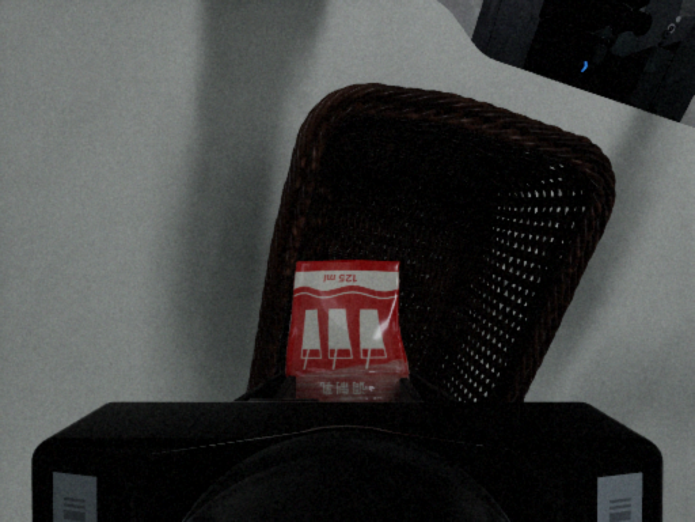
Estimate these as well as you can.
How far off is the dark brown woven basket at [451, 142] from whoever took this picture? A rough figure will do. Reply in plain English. Roughly 19 centimeters from the viewpoint.
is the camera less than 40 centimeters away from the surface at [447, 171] yes
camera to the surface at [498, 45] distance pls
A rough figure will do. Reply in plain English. Around 35 centimeters.
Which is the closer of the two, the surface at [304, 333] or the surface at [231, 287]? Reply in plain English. I'd say the surface at [304, 333].
